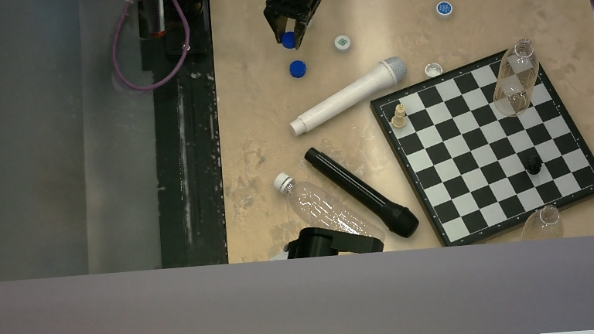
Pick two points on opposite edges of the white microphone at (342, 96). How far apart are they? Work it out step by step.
Actual size ≈ 23.3 cm
Opposite edges: (289, 125), (404, 64)
Size in pixels = √((404 − 289)² + (125 − 64)²) = 130 px
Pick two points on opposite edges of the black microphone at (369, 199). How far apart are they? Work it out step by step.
Actual size ≈ 23.8 cm
Opposite edges: (304, 157), (416, 230)
Size in pixels = √((416 − 304)² + (230 − 157)²) = 134 px
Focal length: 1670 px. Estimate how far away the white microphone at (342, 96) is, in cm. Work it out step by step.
Depth = focal length × actual size / size in pixels = 1670 × 23.3 / 130 = 299.3 cm
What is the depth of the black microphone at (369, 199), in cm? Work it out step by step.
Depth = focal length × actual size / size in pixels = 1670 × 23.8 / 134 = 296.6 cm
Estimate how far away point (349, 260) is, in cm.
179.1
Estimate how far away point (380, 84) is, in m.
2.938
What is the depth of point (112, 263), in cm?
280.4
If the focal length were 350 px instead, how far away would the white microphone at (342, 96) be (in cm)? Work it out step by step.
Depth = focal length × actual size / size in pixels = 350 × 23.3 / 130 = 62.7 cm
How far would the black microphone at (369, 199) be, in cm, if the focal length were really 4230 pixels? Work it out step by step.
Depth = focal length × actual size / size in pixels = 4230 × 23.8 / 134 = 751.3 cm
